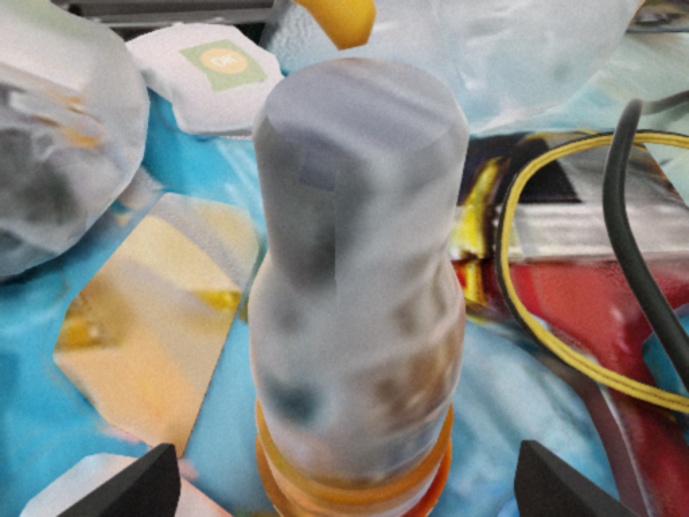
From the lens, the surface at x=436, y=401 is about 8.7 centimeters away.
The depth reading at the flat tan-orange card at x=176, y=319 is 17.5 centimeters.
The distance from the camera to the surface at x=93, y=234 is 20.8 centimeters.
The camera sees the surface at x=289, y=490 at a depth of 11.6 centimeters.
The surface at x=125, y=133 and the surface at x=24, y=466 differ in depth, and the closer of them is the surface at x=24, y=466.
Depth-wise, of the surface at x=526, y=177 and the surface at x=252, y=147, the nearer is the surface at x=526, y=177.
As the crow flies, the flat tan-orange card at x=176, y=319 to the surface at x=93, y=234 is 6.6 centimeters.
